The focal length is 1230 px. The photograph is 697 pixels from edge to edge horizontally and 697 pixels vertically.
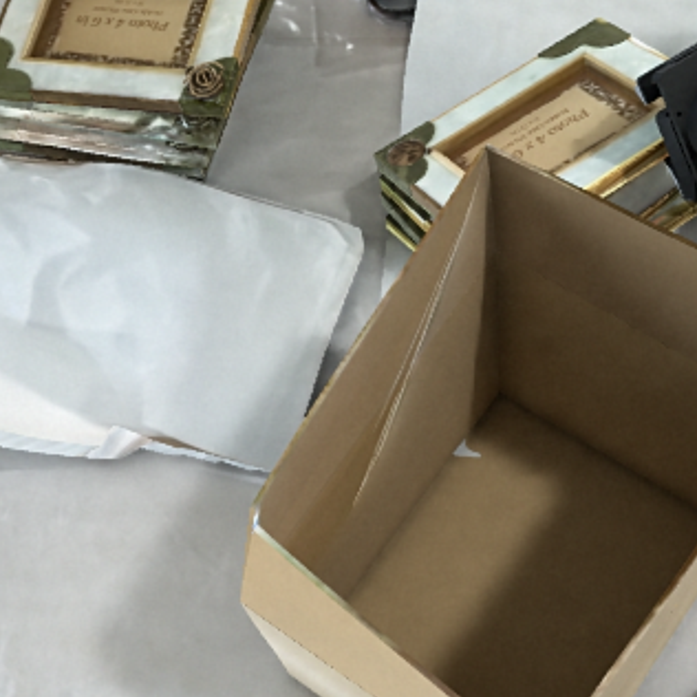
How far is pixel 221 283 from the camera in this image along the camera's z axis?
3.472ft

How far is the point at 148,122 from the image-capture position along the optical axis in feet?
3.630

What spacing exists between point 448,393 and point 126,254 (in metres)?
0.338

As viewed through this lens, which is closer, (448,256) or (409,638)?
(448,256)

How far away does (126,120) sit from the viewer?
111.0cm

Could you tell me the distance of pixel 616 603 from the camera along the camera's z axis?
0.904m

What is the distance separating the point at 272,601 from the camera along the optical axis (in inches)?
26.78

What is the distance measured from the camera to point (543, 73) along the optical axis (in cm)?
105.1

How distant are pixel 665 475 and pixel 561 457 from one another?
0.278 ft

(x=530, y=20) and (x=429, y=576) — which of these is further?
(x=530, y=20)

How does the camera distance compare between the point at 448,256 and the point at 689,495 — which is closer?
the point at 448,256

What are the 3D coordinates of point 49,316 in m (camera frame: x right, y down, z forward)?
(-0.245, -0.025, 1.020)

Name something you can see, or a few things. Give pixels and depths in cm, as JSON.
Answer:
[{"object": "open brown cardboard box", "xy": [645, 411], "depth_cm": 86.0}]

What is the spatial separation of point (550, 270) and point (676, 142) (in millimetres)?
168

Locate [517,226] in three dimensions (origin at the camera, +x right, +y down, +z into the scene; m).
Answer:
(0.106, -0.076, 0.776)

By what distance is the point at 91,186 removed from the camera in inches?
44.35

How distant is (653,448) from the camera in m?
0.898

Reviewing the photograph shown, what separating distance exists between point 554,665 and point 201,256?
45.4 cm
